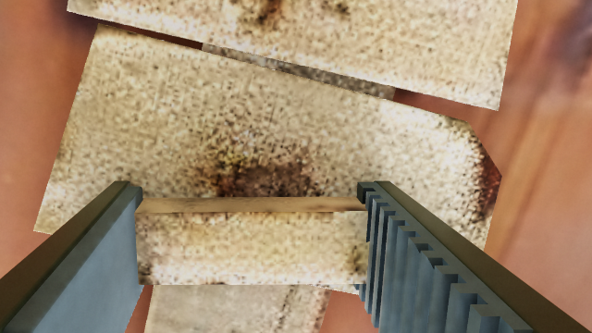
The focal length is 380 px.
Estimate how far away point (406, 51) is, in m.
0.080
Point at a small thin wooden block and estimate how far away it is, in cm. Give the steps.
Location: (337, 235)
Edge pixels: (135, 240), (366, 240)
Apparent size = 366 - 135 = 231 px
Physical size ≈ 4.7 cm
Depth = focal length * physical size / apparent size = 380 * 4.7 / 231 = 7.7 cm
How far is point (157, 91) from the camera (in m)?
0.082
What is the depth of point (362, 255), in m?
0.078
